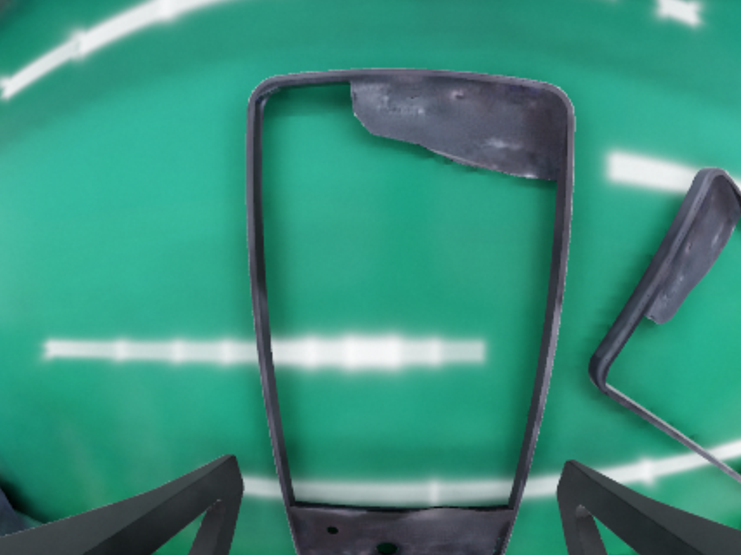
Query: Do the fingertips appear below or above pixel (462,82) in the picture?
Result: Below
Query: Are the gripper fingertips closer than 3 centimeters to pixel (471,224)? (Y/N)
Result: N
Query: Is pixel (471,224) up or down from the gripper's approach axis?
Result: Up
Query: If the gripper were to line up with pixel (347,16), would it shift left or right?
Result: Left
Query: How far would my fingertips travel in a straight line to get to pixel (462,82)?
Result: 106 millimeters
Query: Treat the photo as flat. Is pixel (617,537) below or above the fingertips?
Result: Below
